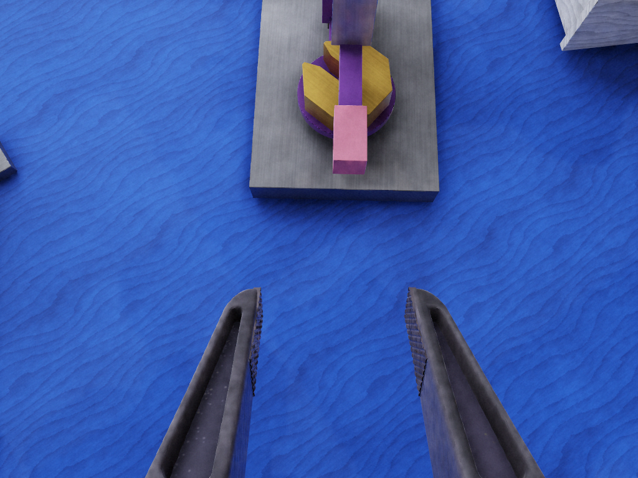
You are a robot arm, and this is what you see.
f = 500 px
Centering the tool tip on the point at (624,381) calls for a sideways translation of 15cm to the right.
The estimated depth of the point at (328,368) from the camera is 26cm.
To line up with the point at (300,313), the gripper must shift left.
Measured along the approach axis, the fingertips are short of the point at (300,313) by 9cm.
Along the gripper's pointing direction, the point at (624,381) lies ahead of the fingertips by 6cm.
